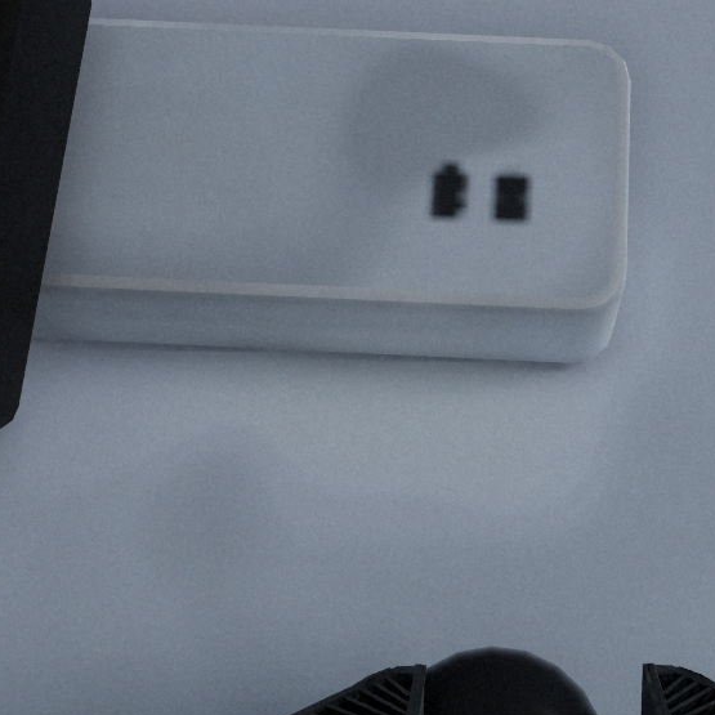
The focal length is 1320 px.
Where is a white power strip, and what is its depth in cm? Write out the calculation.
Position in the image: (338, 159)
Opposite edges: (326, 351), (341, 29)
Size in pixels = √((341 − 326)² + (351 − 29)²) = 322 px
Physical size ≈ 6.7 cm
Distance from the camera = focal length × physical size ÷ size in pixels = 1320 × 6.7 ÷ 322 = 27.5 cm
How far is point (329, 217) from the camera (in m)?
0.262
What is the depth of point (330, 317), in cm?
26.7
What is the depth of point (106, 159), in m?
0.266
